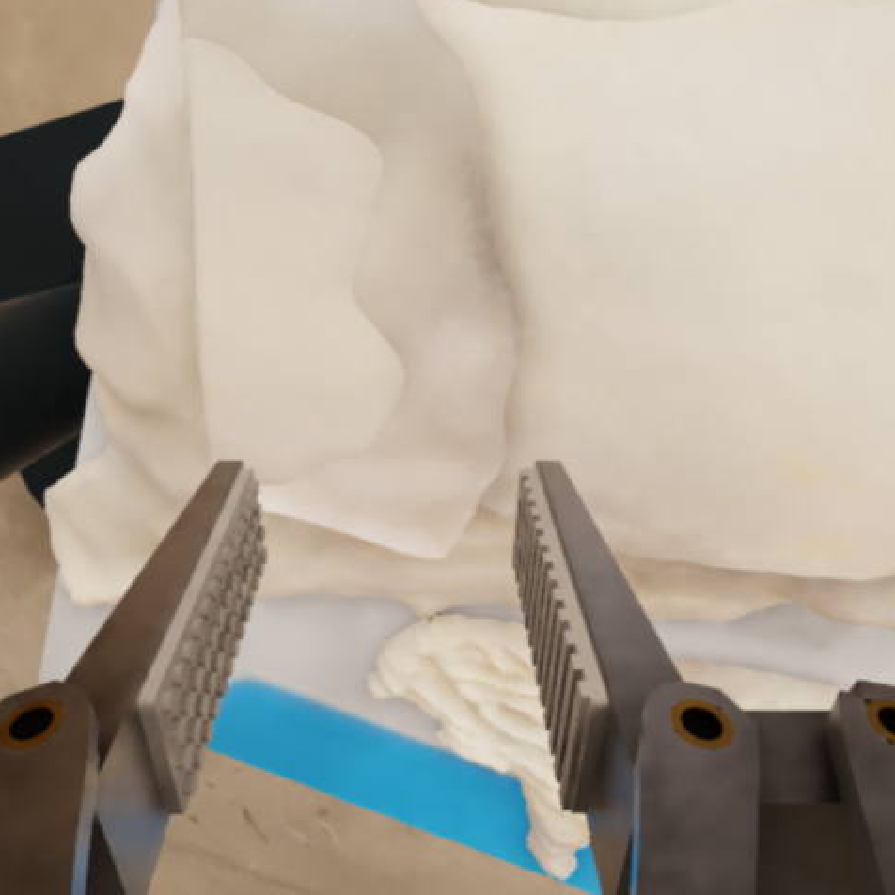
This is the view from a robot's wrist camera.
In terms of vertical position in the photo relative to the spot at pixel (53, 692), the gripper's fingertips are further up.
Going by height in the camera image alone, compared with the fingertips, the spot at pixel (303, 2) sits higher.
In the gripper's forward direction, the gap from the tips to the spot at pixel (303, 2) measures 12.4 cm.
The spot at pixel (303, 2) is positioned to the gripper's left.
